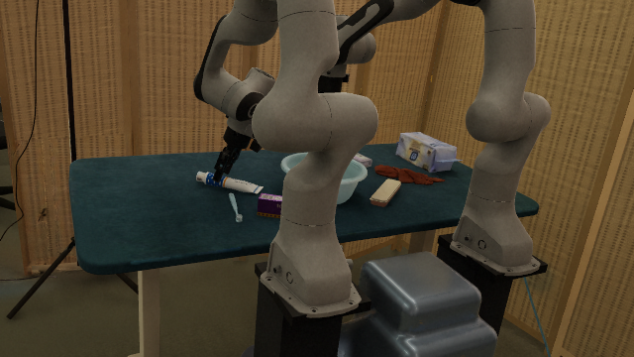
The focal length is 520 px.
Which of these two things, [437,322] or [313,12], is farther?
[437,322]

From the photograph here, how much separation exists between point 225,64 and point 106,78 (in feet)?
1.659

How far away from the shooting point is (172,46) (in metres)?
2.257

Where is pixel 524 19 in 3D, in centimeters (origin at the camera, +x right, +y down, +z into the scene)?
(45.0, -34.5, 113.6)

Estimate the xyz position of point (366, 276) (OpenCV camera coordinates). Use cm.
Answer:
(11.0, 21.9, 117.4)

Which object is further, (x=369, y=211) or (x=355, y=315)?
(x=369, y=211)

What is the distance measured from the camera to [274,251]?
106.2cm

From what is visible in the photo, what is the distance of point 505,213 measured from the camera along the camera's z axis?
4.092 feet

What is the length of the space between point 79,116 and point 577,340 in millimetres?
2256

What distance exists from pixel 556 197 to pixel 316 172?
146.7 centimetres

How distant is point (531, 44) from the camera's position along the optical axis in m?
1.153

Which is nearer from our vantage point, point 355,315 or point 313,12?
point 313,12

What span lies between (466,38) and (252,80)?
1.409 metres

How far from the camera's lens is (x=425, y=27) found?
8.189 feet

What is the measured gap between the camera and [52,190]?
231.7cm

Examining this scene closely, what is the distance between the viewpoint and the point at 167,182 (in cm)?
155.1

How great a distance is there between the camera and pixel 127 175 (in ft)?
5.175
